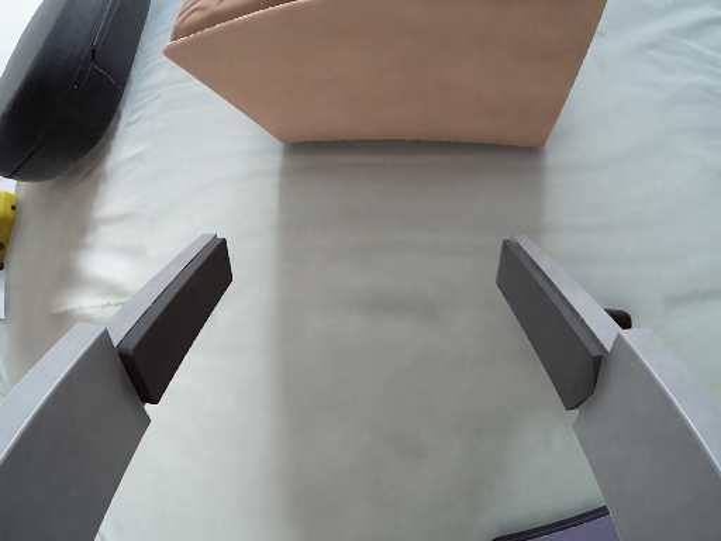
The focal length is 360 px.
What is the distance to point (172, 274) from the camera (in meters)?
0.07

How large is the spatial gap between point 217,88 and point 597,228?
0.18 m

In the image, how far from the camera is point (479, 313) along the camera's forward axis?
0.518ft

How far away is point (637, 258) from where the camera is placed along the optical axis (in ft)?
0.46

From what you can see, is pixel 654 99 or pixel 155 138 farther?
pixel 155 138

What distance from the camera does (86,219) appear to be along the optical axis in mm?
245

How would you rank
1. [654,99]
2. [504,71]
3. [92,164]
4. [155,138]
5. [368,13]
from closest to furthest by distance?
[368,13], [504,71], [654,99], [155,138], [92,164]

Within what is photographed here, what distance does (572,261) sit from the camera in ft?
0.49

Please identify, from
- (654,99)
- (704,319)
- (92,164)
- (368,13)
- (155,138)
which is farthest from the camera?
(92,164)

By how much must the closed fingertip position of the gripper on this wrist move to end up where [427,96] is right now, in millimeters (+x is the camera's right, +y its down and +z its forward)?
(26, -66, 42)

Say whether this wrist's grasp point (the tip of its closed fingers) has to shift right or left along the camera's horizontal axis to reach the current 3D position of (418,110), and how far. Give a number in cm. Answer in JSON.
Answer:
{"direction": "right", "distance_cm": 2.5}

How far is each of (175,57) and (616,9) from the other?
0.881 ft

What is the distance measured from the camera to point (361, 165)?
183mm

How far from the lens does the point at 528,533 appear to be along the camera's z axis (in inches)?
5.05

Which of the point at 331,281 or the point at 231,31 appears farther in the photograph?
the point at 331,281

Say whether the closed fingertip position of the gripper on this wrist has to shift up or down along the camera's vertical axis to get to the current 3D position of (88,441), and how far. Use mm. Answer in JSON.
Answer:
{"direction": "down", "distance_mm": 26}

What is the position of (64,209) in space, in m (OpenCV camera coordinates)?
(-0.287, -0.059, 0.261)

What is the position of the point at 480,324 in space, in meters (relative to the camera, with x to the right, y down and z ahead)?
(0.055, 0.025, 0.157)

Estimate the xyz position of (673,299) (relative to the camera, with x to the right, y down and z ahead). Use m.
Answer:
(0.157, 0.014, 0.131)

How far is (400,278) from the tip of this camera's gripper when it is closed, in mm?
85

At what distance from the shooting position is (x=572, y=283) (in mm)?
62

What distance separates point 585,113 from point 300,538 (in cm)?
28.4

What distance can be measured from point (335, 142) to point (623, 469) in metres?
0.19

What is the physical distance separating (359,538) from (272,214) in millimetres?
184

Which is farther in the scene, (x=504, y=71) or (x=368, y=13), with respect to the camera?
(x=504, y=71)

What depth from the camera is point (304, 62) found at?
11.1cm

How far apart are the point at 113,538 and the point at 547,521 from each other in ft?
1.10
